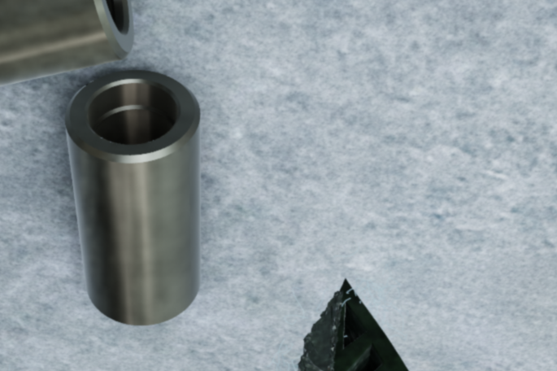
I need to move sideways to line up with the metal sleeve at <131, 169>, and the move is 8 mm left.
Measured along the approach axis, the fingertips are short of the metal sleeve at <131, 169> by 23 mm.
